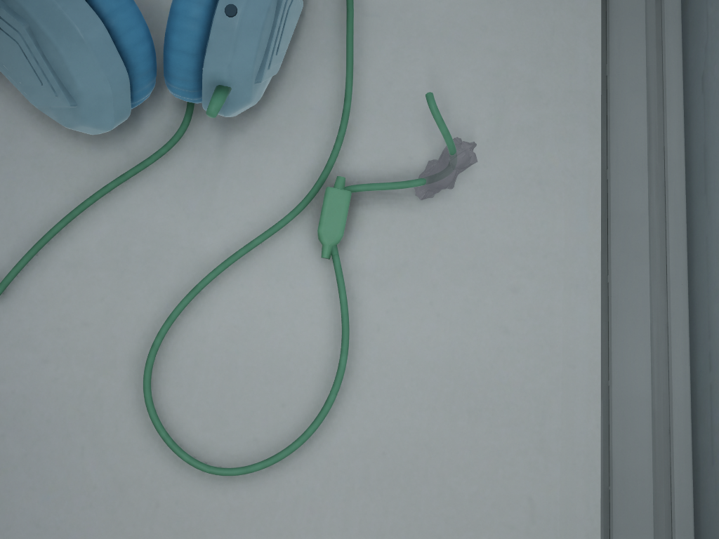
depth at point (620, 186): 80.6 centimeters
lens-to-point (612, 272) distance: 79.0 centimeters
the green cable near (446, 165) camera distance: 74.1 centimeters
